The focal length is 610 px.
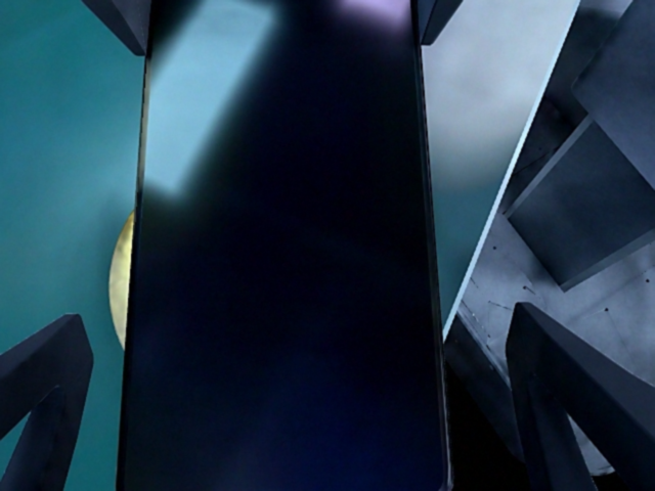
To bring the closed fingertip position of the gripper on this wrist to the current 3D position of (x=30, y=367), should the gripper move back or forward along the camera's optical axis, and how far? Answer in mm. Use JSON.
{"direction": "back", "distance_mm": 24}

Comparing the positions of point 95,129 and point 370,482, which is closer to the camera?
point 370,482

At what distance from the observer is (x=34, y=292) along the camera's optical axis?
0.785ft

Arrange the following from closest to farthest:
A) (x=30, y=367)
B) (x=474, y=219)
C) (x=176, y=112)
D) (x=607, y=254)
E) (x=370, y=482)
(x=30, y=367) < (x=370, y=482) < (x=176, y=112) < (x=474, y=219) < (x=607, y=254)

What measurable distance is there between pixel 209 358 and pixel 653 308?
0.73 m

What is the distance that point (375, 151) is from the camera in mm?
147

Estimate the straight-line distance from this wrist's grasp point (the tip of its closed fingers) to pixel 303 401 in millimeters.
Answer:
16

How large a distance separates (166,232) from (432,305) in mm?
63

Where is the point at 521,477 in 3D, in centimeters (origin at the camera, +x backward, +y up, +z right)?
(-89.9, -34.1, 28.5)

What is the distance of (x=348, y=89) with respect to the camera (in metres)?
0.15

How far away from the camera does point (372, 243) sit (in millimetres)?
140

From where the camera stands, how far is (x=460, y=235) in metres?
0.25

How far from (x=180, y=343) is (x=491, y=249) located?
26.07 inches

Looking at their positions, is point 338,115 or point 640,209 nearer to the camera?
point 338,115

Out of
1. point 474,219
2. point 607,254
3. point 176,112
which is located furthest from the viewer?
point 607,254

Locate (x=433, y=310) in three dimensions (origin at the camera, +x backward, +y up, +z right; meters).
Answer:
(-0.137, -0.015, 0.024)

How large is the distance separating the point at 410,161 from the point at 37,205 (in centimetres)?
17.3

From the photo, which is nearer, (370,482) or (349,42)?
(370,482)

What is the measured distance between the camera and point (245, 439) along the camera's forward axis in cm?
12.8

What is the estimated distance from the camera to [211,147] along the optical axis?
14.7cm

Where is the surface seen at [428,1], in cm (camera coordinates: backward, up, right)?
(-14.4, 5.7, 2.4)

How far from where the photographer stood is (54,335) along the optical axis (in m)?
0.11

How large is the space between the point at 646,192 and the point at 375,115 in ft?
1.47

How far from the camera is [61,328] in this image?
11.7cm

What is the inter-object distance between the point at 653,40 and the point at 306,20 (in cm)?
33.8

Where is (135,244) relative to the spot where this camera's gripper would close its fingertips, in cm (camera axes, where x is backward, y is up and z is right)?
(-1.1, 1.8, -3.8)

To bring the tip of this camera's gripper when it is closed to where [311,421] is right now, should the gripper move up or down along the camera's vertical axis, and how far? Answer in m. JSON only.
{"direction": "down", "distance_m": 0.020}
